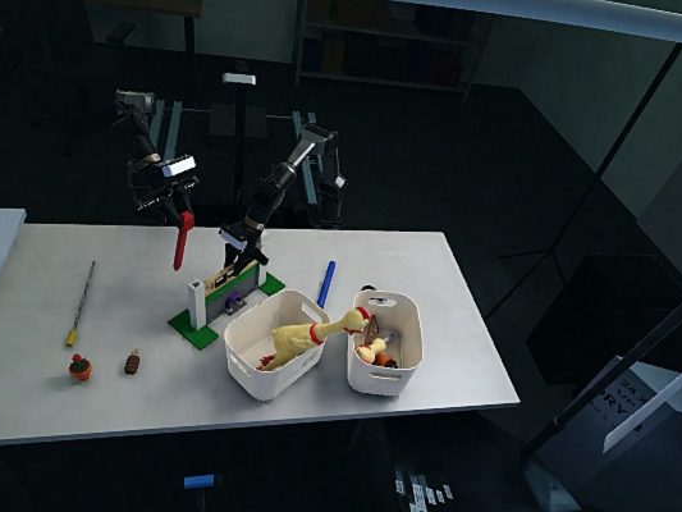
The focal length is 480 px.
What distance is the fence at [191, 325] from the camera at in feet? Round it. -> 4
In this image, which is closer: the dark grey board at [218, 305] or the yellow rubber chicken at [285, 342]? -> yellow rubber chicken
Please report the distance between the lens and the trellis at [228, 278]. [feet] Round it. -> 4
how far apart the trellis at [228, 278] and the yellow rubber chicken at [285, 342]
[feet] Round it. -> 1
